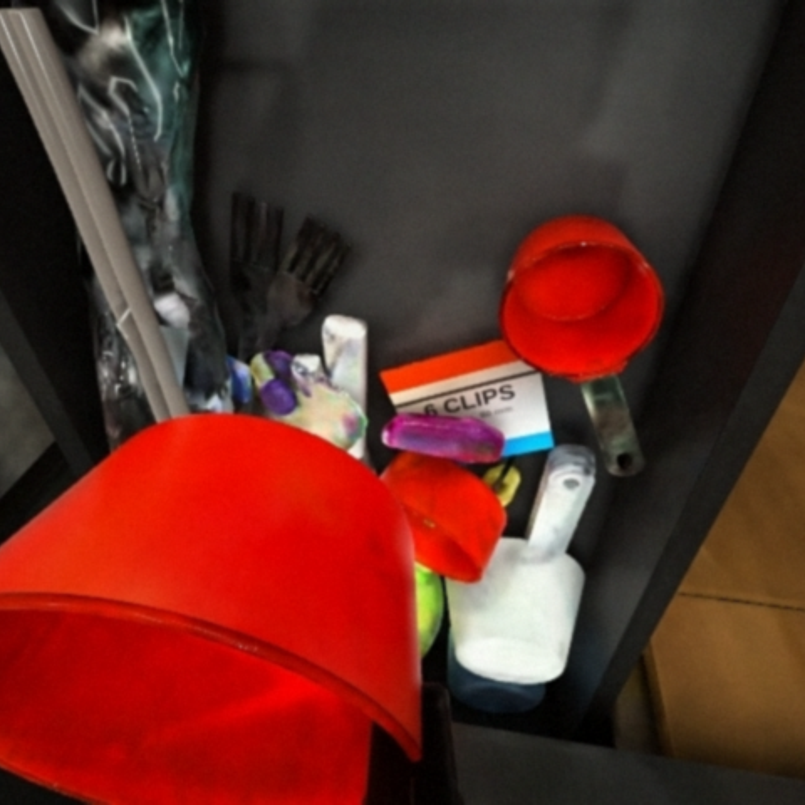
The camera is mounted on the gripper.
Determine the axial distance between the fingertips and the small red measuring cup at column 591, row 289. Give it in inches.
5.9 inches
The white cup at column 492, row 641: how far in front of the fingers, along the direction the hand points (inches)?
6.2 inches
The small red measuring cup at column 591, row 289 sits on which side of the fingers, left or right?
Right
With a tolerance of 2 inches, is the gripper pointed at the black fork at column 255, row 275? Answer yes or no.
No
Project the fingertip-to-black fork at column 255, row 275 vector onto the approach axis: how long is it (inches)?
6.9 inches
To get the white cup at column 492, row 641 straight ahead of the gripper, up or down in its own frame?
Down
